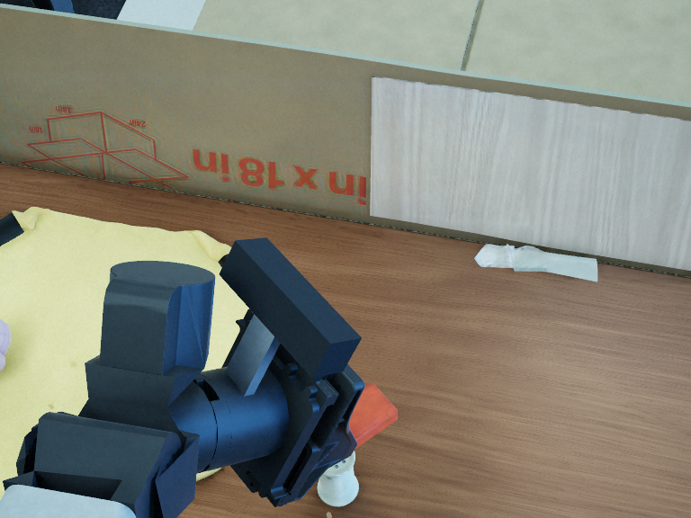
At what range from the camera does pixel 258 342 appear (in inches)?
28.76

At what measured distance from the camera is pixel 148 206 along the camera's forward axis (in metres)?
1.094

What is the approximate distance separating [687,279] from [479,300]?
0.166 metres

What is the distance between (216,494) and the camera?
936 mm

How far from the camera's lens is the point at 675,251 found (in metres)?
1.012

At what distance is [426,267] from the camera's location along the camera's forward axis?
104.2 cm

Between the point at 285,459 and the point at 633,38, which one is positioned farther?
the point at 633,38

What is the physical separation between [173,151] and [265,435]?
387mm

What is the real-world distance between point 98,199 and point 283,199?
0.524 feet

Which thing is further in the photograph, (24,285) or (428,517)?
(24,285)

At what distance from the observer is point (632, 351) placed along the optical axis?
98.6 cm

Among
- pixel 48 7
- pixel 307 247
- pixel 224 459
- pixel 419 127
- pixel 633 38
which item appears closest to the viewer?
pixel 224 459

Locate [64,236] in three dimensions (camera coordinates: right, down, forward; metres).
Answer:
(-0.234, -0.018, 1.077)

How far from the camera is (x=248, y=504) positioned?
0.930 metres

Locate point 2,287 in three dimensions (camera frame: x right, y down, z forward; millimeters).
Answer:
(-278, 23, 1050)

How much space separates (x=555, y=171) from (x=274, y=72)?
0.743 feet

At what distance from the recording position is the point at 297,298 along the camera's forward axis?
0.715m

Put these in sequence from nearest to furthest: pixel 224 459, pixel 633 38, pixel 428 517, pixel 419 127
pixel 224 459 → pixel 428 517 → pixel 419 127 → pixel 633 38

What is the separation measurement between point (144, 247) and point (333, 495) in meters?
0.280

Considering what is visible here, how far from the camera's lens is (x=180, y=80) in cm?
101.7

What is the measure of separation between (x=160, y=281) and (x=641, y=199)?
17.47 inches

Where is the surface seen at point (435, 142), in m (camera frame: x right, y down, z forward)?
(0.069, -0.089, 0.994)

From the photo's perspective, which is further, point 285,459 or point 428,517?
point 428,517
